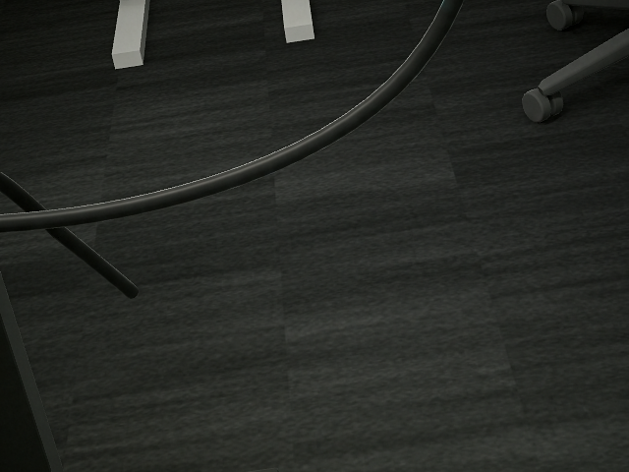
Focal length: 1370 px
### What's the depth of pixel (51, 450) in this frame?
A. 3.36 m B. 0.78 m C. 1.62 m
C

### What's the depth of pixel (568, 383) in this frame?
A. 3.93 m B. 0.85 m C. 1.82 m
C

### What's the depth of pixel (195, 380) in this frame?
A. 1.24 m B. 0.79 m C. 1.94 m
C

### What's the depth of pixel (290, 456) in this frame?
A. 1.78 m B. 1.08 m C. 0.40 m D. 0.66 m
A

